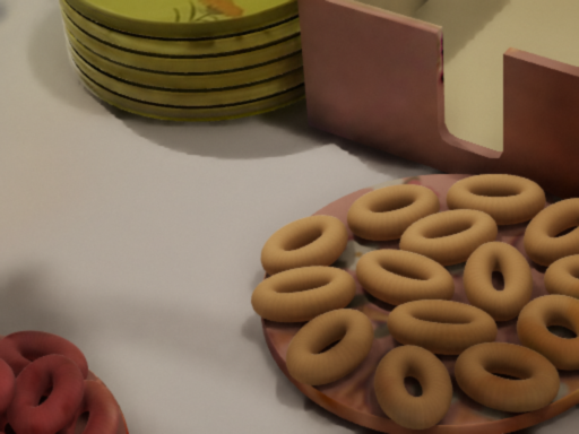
Input: If you stretched a string from the tan ring located at [508, 397] straight to the tan hair tie located at [390, 213], how long would it be? Use a full sentence.
Output: The distance of the tan ring located at [508, 397] from the tan hair tie located at [390, 213] is about 7.6 centimeters.
Input: Depth of the red hair tie located at [65, 395] from the viewer? Use a full sentence.
Output: From the viewpoint of this photo, the red hair tie located at [65, 395] is 41.9 centimeters away.
Input: Camera-wise, the tan ring located at [508, 397] or the spot at pixel [344, 33], which is closer? Use a full sentence.
Output: Measured from the camera, the closer of the tan ring located at [508, 397] and the spot at pixel [344, 33] is the tan ring located at [508, 397].
Input: I want to know how far the tan hair tie located at [390, 213] is from the camera. Use a full sentence.
Output: The tan hair tie located at [390, 213] sits 47.6 centimeters from the camera.
Input: In this picture, how far from the camera is the spot at pixel [213, 11]? Use a full sentence.
Output: Looking through the camera, the spot at pixel [213, 11] is about 51.9 centimeters away.
Input: How far is the red hair tie located at [65, 395] to the spot at pixel [344, 33]? Use a full sentence.
Output: Going straight from the red hair tie located at [65, 395] to the spot at pixel [344, 33] covers 14.7 centimeters.
Input: distance camera the spot at pixel [196, 78]
Use a full sentence.
Output: The distance between the camera and the spot at pixel [196, 78] comes out to 52.7 centimeters.
